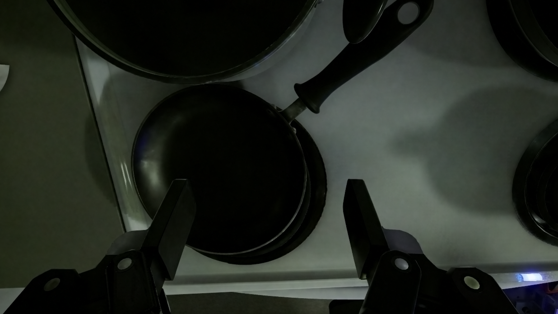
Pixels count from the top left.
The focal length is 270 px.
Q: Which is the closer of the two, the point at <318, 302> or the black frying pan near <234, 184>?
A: The point at <318, 302> and the black frying pan near <234, 184> differ in depth, and the closer of them is the black frying pan near <234, 184>.
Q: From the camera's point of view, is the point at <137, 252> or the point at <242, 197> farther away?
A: Of the point at <242, 197> and the point at <137, 252>, the one farther from the camera is the point at <242, 197>.
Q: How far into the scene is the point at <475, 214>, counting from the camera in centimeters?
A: The z-distance from the camera to the point at <475, 214> is 34.5 cm.
